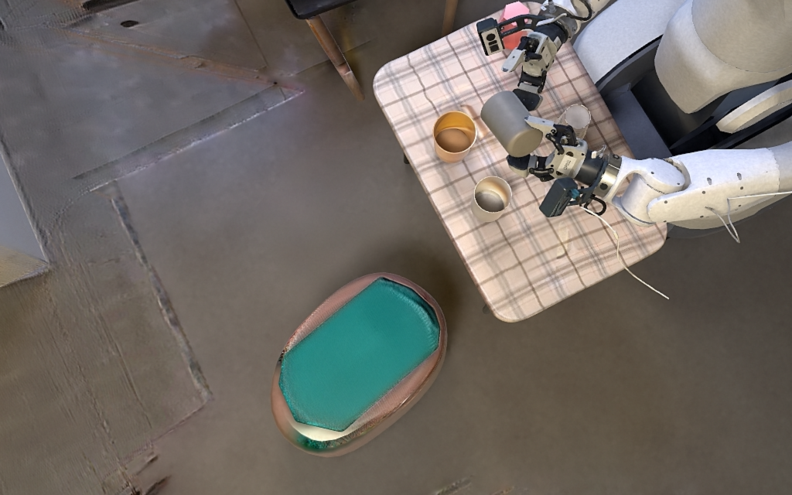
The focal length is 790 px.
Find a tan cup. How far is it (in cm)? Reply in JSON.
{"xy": [447, 135], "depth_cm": 163.9}
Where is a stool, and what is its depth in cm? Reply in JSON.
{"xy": [339, 444], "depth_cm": 158.2}
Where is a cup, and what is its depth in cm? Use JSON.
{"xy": [497, 107], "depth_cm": 135.1}
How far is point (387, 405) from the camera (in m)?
1.59
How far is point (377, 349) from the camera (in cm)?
160.0
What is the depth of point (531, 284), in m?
1.58
